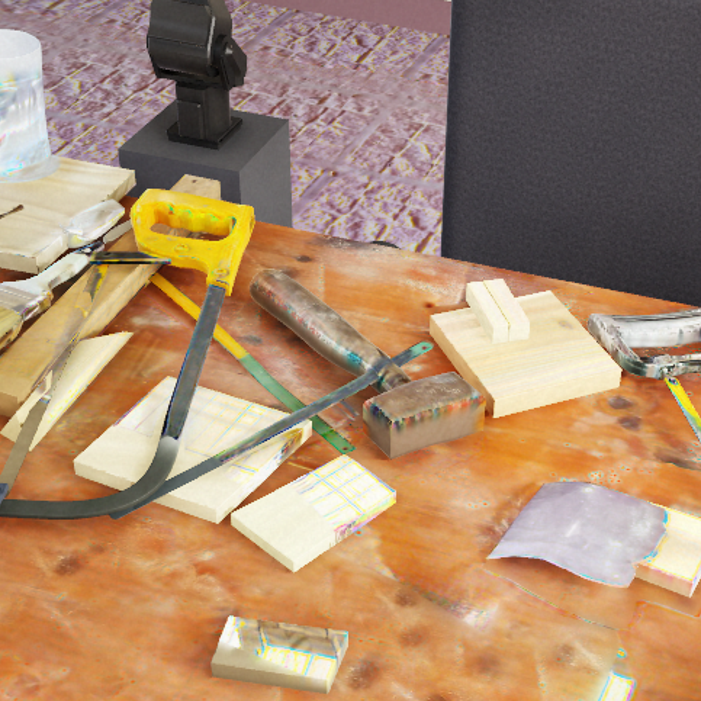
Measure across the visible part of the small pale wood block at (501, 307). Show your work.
Physical size ≈ 3.7 cm
Edges: (479, 322), (514, 300)
Size in pixels = √((514 - 479)² + (322 - 300)²) = 41 px
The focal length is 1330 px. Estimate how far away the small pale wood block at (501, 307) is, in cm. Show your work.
Distance = focal length · physical size / size in pixels = 1330 · 3.7 / 41 = 120.0 cm
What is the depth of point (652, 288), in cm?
176.2
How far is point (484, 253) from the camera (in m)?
1.79
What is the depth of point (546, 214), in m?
1.74
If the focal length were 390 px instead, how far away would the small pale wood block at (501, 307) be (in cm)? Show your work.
Distance = focal length · physical size / size in pixels = 390 · 3.7 / 41 = 35.2 cm
